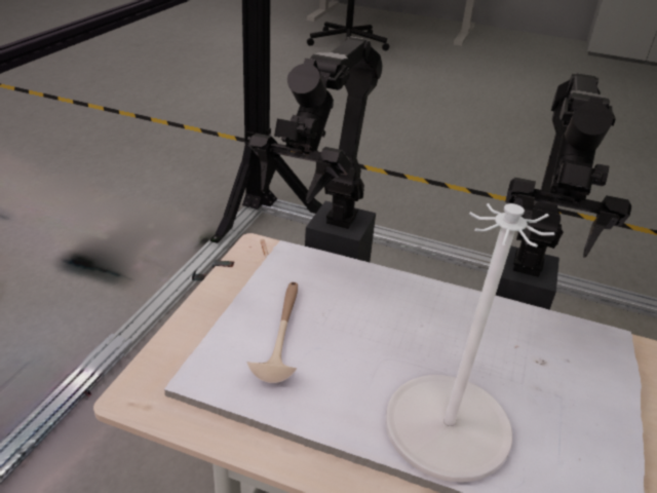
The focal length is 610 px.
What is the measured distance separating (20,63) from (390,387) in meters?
1.09

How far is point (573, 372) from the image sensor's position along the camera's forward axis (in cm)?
114.9

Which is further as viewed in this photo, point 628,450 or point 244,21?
point 244,21

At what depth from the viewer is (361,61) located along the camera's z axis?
134.1cm

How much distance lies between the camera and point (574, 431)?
1.03 m

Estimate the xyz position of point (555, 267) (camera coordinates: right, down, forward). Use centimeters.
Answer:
(53.3, 4.9, 142.5)

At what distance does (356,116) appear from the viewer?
138.3cm

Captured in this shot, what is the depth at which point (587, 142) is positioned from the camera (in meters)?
0.94

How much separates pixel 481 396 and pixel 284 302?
1.393 feet

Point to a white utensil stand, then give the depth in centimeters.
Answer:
(441, 406), 104.8 centimeters

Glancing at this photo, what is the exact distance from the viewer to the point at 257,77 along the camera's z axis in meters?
2.39

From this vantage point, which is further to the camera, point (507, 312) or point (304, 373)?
point (507, 312)

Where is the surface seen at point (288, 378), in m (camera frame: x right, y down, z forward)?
(-0.071, 0.237, 1.095)

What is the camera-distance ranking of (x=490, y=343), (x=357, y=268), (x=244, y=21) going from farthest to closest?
(x=244, y=21)
(x=357, y=268)
(x=490, y=343)

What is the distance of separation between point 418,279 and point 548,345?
0.999 ft

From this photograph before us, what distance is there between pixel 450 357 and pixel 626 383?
328 mm

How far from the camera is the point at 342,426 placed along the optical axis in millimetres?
1015

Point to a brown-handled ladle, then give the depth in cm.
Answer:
[279,370], 104.4 cm

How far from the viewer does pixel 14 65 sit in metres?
1.37
